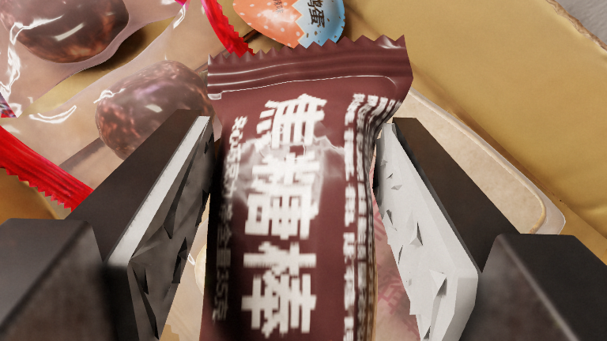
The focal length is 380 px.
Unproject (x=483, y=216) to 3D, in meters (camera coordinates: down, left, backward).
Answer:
(0.005, -0.021, -0.044)

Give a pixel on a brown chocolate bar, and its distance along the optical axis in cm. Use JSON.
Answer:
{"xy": [297, 272], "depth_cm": 5.9}

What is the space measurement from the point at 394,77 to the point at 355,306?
4.1cm

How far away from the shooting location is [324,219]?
0.196 ft

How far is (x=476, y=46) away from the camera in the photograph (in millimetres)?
149

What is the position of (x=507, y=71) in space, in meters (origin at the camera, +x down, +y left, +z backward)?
(-0.038, -0.079, -0.145)

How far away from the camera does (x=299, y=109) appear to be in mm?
67

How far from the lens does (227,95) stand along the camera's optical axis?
81 millimetres

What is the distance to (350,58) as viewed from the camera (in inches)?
2.80

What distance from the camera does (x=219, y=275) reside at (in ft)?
0.20

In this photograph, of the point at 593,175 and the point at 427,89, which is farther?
the point at 427,89

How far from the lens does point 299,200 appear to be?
0.200 ft

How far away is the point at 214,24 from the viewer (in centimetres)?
13.6

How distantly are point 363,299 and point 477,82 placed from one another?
131 mm

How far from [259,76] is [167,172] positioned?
0.117 ft

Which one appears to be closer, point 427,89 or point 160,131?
point 160,131

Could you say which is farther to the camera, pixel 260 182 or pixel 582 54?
pixel 582 54

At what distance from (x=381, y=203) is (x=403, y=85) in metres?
0.02
